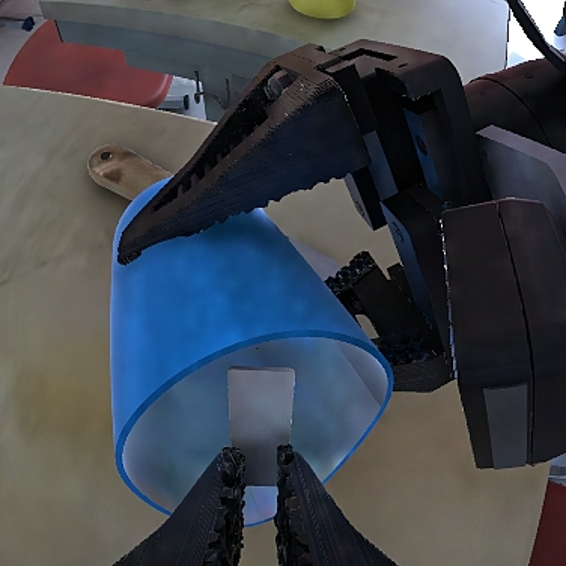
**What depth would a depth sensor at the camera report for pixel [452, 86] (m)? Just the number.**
0.093

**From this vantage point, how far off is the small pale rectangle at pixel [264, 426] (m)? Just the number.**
0.087

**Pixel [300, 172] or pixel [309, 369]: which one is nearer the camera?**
pixel [300, 172]

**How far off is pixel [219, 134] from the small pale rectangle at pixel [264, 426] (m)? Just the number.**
0.090

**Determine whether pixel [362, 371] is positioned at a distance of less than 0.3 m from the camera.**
Yes.

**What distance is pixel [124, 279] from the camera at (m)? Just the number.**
0.123

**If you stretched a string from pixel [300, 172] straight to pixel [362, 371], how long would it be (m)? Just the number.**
0.055

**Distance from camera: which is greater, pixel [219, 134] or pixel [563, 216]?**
pixel [219, 134]

